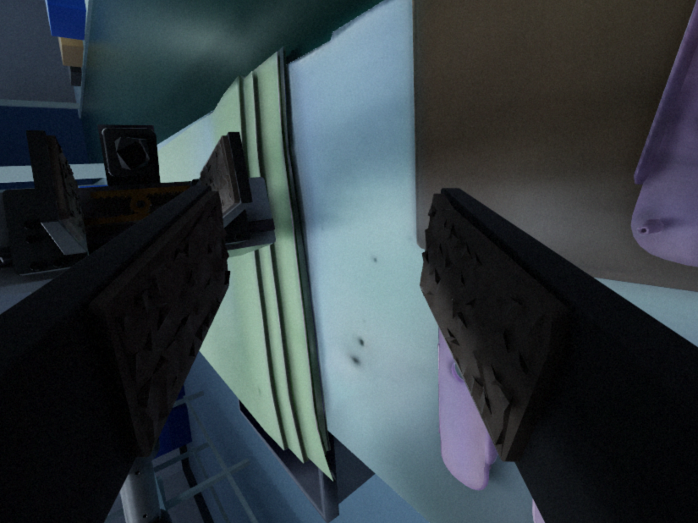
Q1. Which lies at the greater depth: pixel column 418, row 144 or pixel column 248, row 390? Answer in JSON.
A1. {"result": "pixel column 248, row 390"}

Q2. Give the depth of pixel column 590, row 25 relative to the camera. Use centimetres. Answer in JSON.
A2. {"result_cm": 12.0}

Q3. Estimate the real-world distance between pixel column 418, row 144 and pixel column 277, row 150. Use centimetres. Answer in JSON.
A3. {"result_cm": 15.5}

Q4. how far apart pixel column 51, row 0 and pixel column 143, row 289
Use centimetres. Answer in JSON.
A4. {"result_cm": 187.9}

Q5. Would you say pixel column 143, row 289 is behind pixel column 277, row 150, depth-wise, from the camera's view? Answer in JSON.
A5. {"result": false}

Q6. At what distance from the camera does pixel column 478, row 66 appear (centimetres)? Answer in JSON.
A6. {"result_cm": 15.1}

